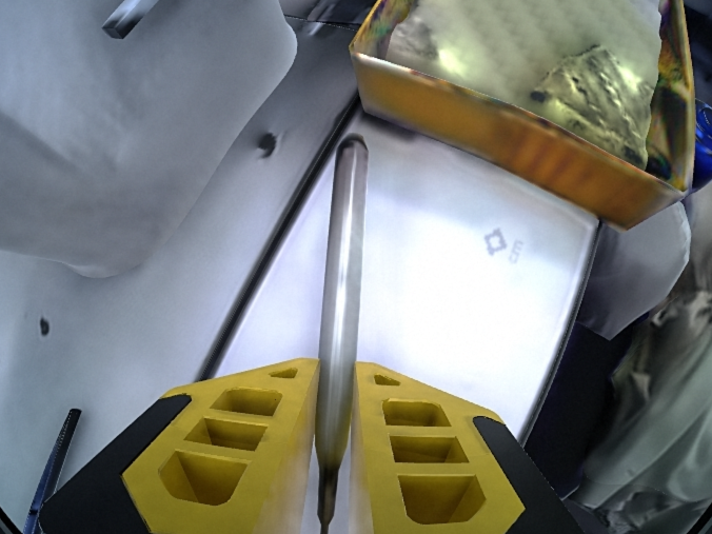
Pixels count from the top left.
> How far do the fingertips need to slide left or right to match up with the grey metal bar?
Left: 0.046 metres.
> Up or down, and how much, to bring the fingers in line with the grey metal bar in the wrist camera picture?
Up: 0.086 metres.
